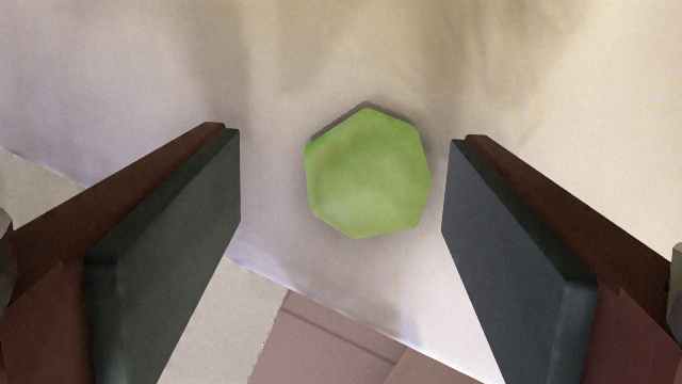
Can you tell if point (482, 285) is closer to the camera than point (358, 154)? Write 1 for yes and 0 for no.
1

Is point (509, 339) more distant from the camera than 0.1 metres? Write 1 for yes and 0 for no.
0

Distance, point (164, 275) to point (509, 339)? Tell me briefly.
roughly 0.041 metres

